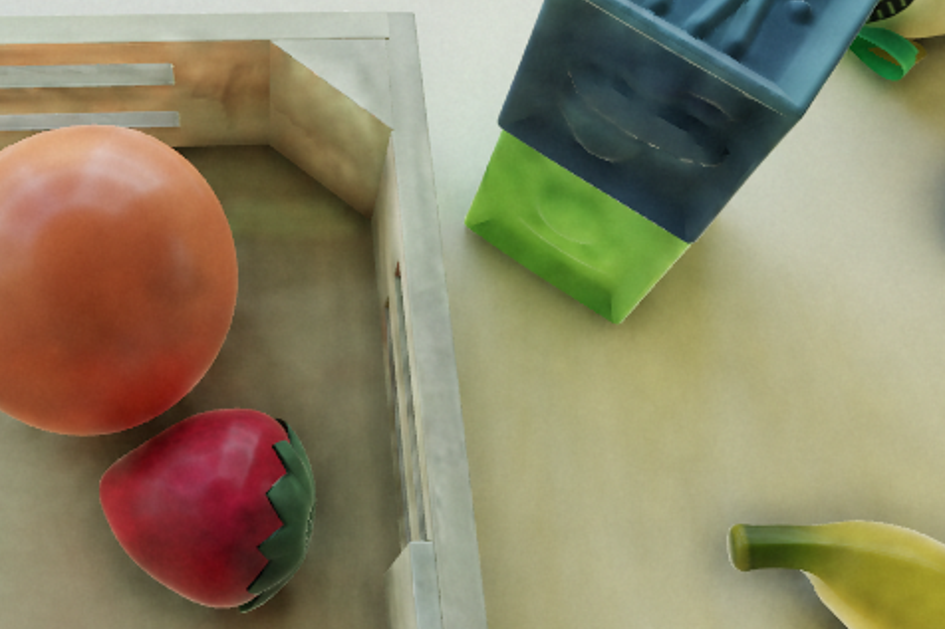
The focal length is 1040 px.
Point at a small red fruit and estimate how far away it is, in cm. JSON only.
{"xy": [255, 522], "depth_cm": 22.2}
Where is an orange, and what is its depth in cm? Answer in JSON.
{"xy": [26, 266], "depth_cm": 20.8}
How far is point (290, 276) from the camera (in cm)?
28.8
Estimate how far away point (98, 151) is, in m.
0.221
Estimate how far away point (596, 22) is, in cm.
21.1
